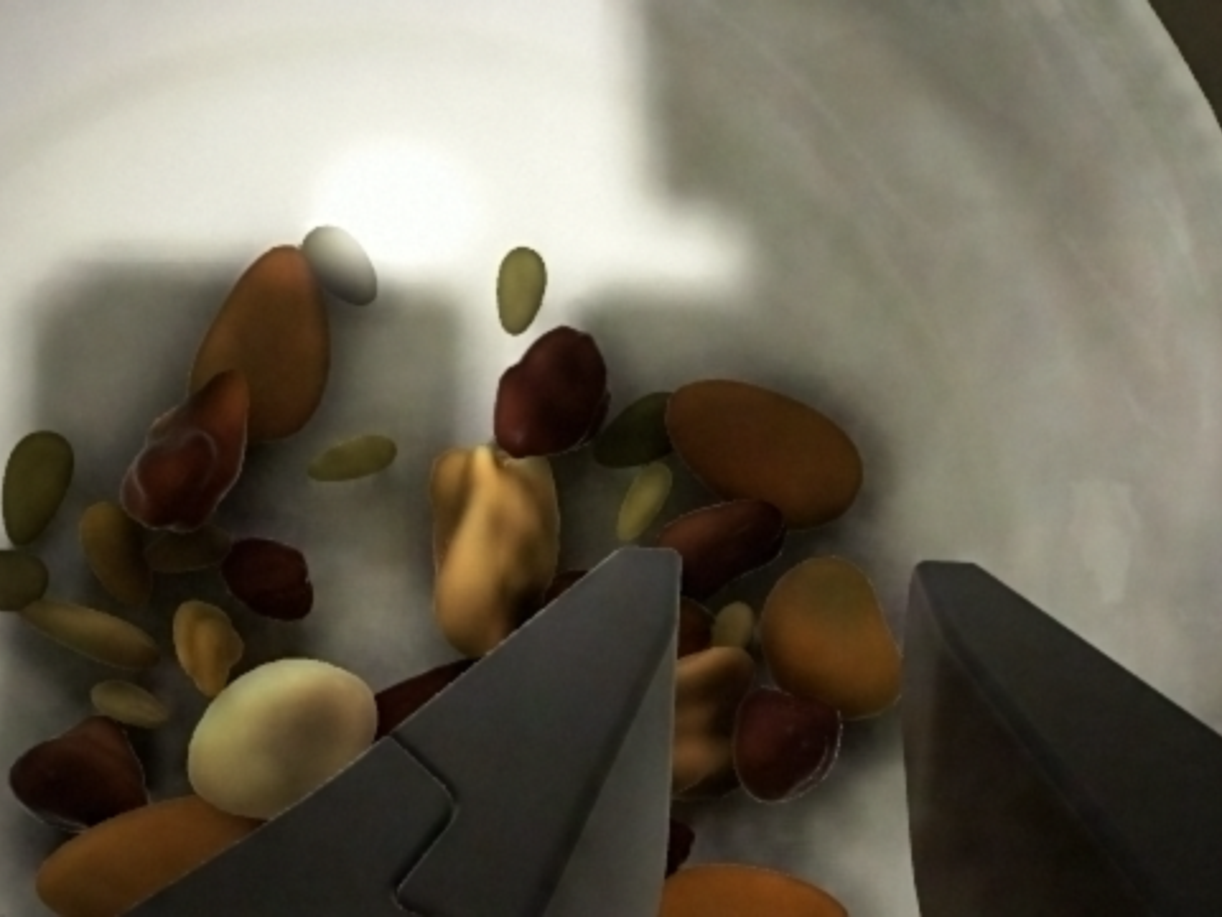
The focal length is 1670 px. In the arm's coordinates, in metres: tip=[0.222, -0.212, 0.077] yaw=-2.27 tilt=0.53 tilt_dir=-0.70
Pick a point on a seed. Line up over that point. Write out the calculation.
Seed: pixel (6, 584)
Spot straight below the gripper: (753, 633)
Offset right in the image ~ -0.075 m
Offset up in the image ~ 0.002 m
Image right, in the arm's axes = (cos(yaw), sin(yaw)) = (cos(-2.27), sin(-2.27)) = (-0.644, -0.765)
Image up, in the arm's axes = (-sin(yaw), cos(yaw)) = (0.765, -0.644)
Move = offset right * image right + offset up * image up = -0.075 * (-0.644, -0.765) + 0.002 * (0.765, -0.644) = (0.050, 0.056) m
Target = tip + move = (0.222, -0.212) + (0.050, 0.056) = (0.272, -0.156) m
Distance to move = sqrt(0.050**2 + 0.056**2) = 0.075 m
Lined up before moving (within 0.02 m)? 0.075 >= 0.02, so no
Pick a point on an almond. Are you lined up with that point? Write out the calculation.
Almond: pixel (281, 301)
Spot straight below the gripper: (753, 633)
Offset right in the image ~ -0.050 m
Offset up in the image ~ 0.032 m
Image right, in the arm's axes = (cos(yaw), sin(yaw)) = (cos(-2.27), sin(-2.27)) = (-0.644, -0.765)
Image up, in the arm's axes = (-sin(yaw), cos(yaw)) = (0.765, -0.644)
Move = offset right * image right + offset up * image up = -0.050 * (-0.644, -0.765) + 0.032 * (0.765, -0.644) = (0.057, 0.018) m
Target = tip + move = (0.222, -0.212) + (0.057, 0.018) = (0.279, -0.194) m
Distance to move = sqrt(0.057**2 + 0.018**2) = 0.060 m
Lined up (within 0.02 m)? 0.060 >= 0.02, so no
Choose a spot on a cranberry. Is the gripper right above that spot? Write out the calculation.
Cranberry: pixel (194, 469)
Spot straight below the gripper: (753, 633)
Offset right in the image ~ -0.056 m
Offset up in the image ~ 0.013 m
Image right, in the arm's axes = (cos(yaw), sin(yaw)) = (cos(-2.27), sin(-2.27)) = (-0.644, -0.765)
Image up, in the arm's axes = (-sin(yaw), cos(yaw)) = (0.765, -0.644)
Move = offset right * image right + offset up * image up = -0.056 * (-0.644, -0.765) + 0.013 * (0.765, -0.644) = (0.046, 0.034) m
Target = tip + move = (0.222, -0.212) + (0.046, 0.034) = (0.268, -0.178) m
Distance to move = sqrt(0.046**2 + 0.034**2) = 0.057 m
Lined up (within 0.02 m)? 0.057 >= 0.02, so no
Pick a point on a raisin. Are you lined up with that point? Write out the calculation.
Raisin: pixel (260, 566)
Spot straight below the gripper: (753, 633)
Offset right in the image ~ -0.050 m
Offset up in the image ~ 0.005 m
Image right, in the arm's axes = (cos(yaw), sin(yaw)) = (cos(-2.27), sin(-2.27)) = (-0.644, -0.765)
Image up, in the arm's axes = (-sin(yaw), cos(yaw)) = (0.765, -0.644)
Move = offset right * image right + offset up * image up = -0.050 * (-0.644, -0.765) + 0.005 * (0.765, -0.644) = (0.036, 0.035) m
Target = tip + move = (0.222, -0.212) + (0.036, 0.035) = (0.258, -0.177) m
Distance to move = sqrt(0.036**2 + 0.035**2) = 0.050 m
Lined up (within 0.02 m)? 0.050 >= 0.02, so no
